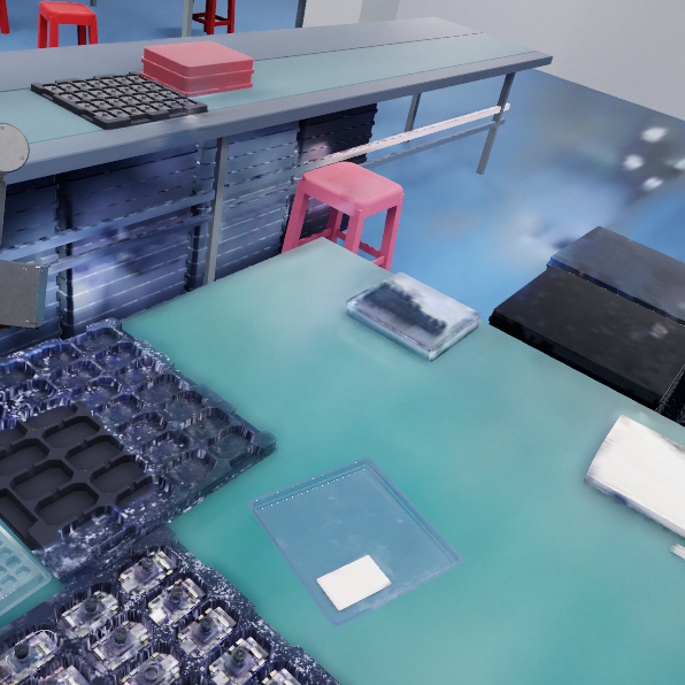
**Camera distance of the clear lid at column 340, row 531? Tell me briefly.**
Roughly 1.01 m from the viewpoint.

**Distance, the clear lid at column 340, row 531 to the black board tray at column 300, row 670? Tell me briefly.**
About 0.23 m, straight-line.

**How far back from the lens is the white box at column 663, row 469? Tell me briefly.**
About 1.24 m from the camera.

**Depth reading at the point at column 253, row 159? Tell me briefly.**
It's roughly 2.82 m from the lens.

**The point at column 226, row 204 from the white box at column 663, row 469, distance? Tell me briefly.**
My estimate is 1.99 m.

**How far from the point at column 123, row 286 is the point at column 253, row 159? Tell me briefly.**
About 0.70 m, straight-line.

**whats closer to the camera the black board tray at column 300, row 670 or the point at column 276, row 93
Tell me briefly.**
Going with the black board tray at column 300, row 670.

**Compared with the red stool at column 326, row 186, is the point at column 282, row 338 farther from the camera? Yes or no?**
no

